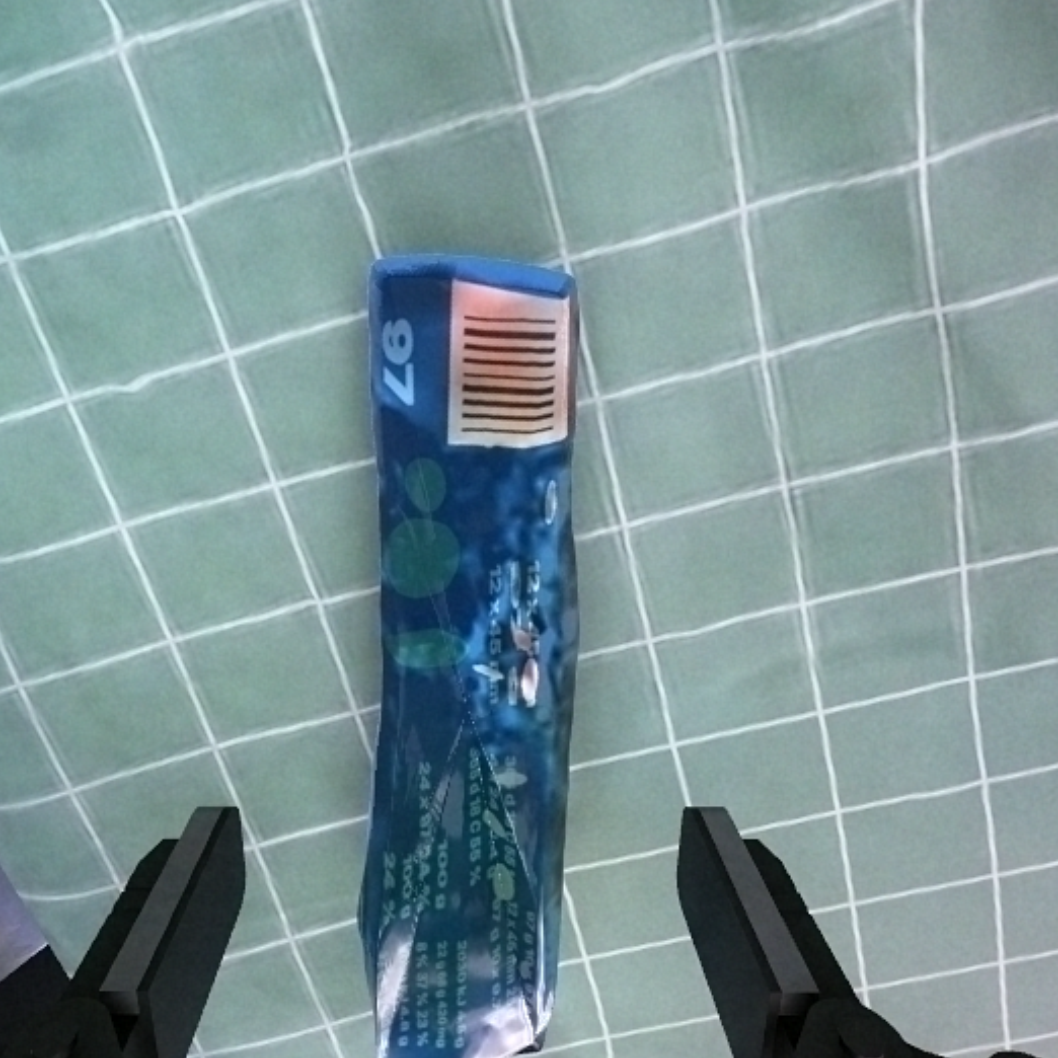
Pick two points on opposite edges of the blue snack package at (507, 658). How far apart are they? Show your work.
Actual size ≈ 4.8 cm
Opposite edges: (383, 657), (577, 660)
Size in pixels = √((577 - 383)² + (660 - 657)²) = 194 px
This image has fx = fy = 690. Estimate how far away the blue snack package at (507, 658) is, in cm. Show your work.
Distance = focal length × actual size / size in pixels = 690 × 4.8 / 194 = 17.1 cm
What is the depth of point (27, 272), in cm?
18.2
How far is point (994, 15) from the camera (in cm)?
16.5
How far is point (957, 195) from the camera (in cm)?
17.7
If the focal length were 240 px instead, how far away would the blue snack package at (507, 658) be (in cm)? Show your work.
Distance = focal length × actual size / size in pixels = 240 × 4.8 / 194 = 5.9 cm
